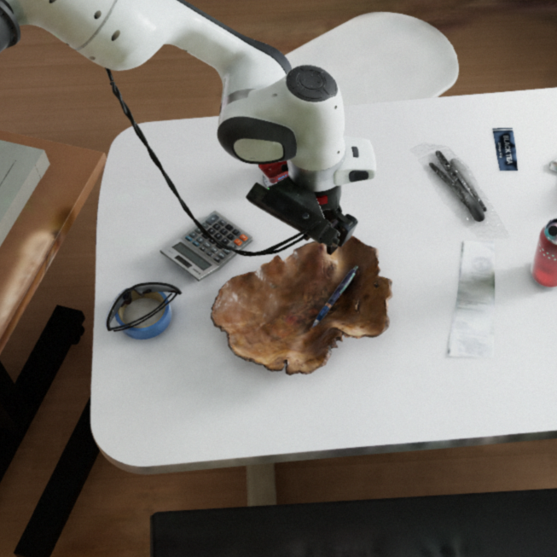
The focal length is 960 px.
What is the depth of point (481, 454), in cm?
235.0
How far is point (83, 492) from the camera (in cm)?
231.0
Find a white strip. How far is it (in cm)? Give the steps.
Pixel: (478, 269)
Opposite edges: (456, 298), (494, 299)
Apparent size = √((494 - 456)² + (299 - 298)²) = 38 px
True size ≈ 6.7 cm
Depth = focal length · true size / apparent size = 960 · 6.7 / 38 = 169.3 cm
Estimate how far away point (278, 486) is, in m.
2.313
